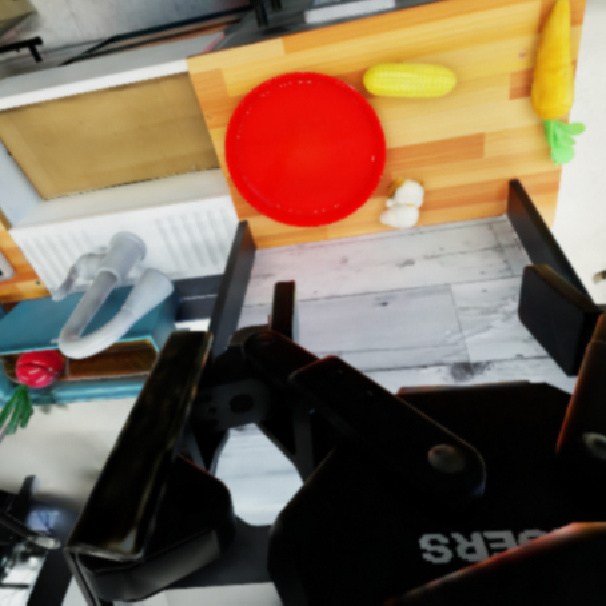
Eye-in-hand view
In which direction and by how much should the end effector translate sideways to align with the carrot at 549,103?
20 cm right
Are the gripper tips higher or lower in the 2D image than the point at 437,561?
higher
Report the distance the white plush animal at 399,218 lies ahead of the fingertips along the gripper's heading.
37 cm
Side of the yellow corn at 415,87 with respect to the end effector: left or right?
right
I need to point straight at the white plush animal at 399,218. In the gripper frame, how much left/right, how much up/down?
7 cm right and 8 cm down
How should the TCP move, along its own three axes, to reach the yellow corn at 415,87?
7 cm right, 6 cm up and 34 cm forward
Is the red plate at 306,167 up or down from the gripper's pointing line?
down
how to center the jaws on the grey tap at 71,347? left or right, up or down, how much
27 cm left and 17 cm down
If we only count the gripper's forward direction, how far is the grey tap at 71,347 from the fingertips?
23 cm
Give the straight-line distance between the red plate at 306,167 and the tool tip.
40 cm
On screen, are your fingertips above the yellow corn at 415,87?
no
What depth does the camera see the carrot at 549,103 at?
45 cm
